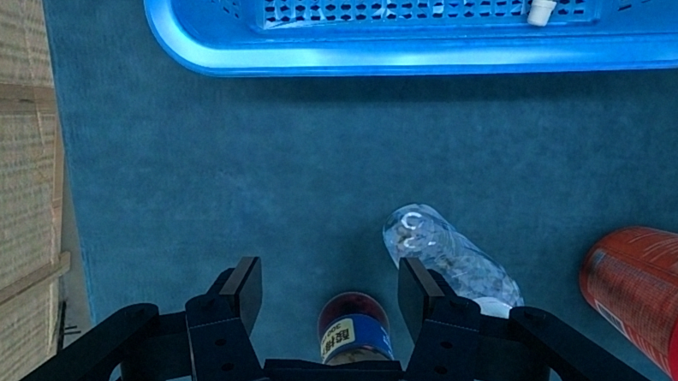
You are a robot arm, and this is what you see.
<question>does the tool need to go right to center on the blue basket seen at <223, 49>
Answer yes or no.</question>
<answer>no</answer>
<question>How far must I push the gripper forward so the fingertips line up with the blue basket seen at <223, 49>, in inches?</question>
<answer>Something like 2.9 inches.</answer>
